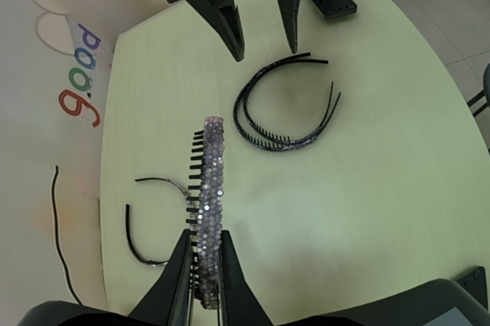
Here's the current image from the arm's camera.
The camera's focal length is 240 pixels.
> Looking at this frame, should the TCP go left to align with the dark glitter headband at (273, 67)?
no
> Robot self-check: advance 40 cm in gripper direction; still short of the dark glitter headband at (273, 67)?
no
